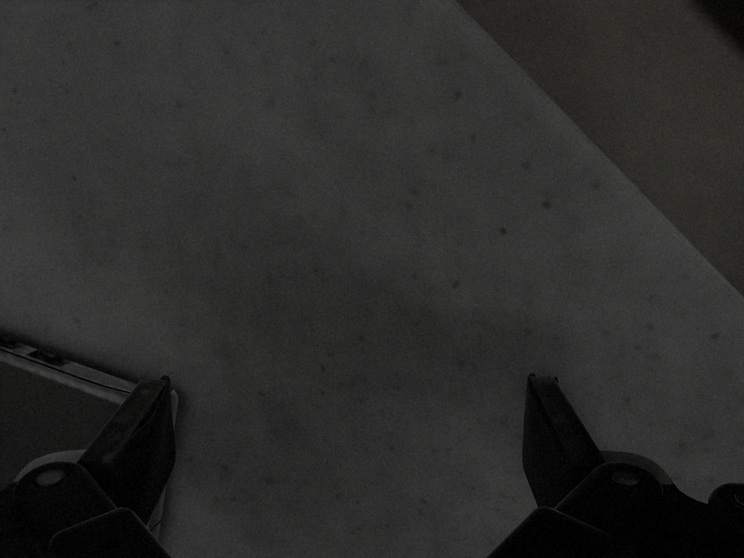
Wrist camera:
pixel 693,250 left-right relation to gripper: right
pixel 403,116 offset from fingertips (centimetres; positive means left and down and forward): -1.5, -6.7, 4.2
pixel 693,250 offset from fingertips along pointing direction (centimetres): 1.7
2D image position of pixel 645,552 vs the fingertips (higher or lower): lower
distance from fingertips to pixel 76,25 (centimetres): 14.9
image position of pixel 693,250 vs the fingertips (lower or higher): higher
